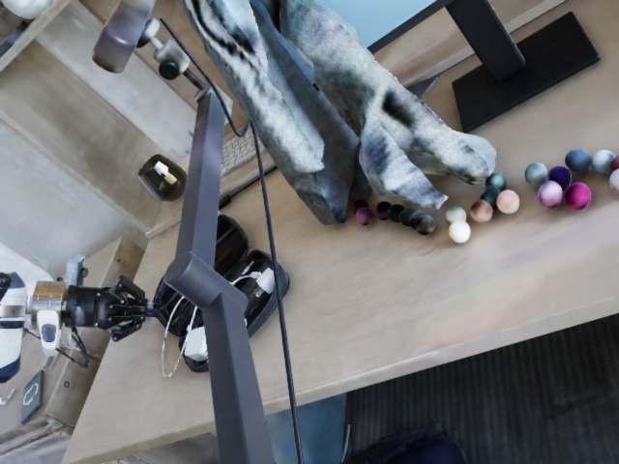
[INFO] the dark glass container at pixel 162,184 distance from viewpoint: 1378 millimeters
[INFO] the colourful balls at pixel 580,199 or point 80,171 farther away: point 80,171
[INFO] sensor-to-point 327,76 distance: 764 millimeters
